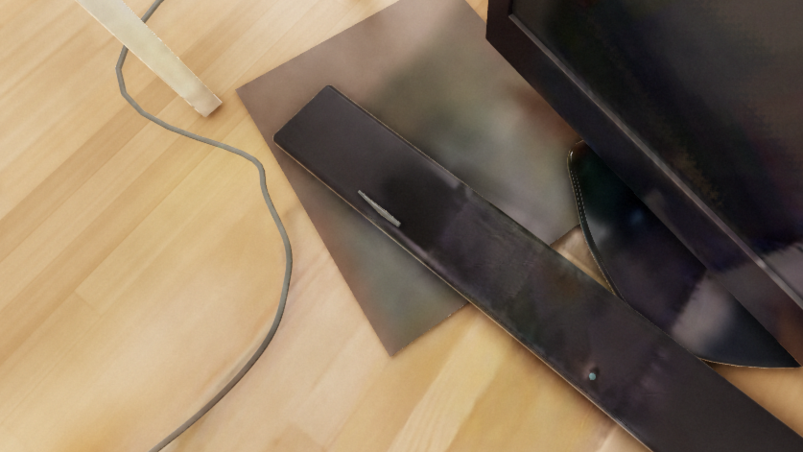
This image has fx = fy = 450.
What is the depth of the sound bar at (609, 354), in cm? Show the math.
Physical span: about 11.8 cm
Edge pixels: (581, 393), (640, 314)
Span in the image = sqrt((640 - 581)^2 + (393 - 314)^2) = 99 px
Depth = focal length * physical span / span in the image = 450 * 11.8 / 99 = 53.6 cm
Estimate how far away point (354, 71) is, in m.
0.695
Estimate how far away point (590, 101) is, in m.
0.524
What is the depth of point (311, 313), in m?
0.575
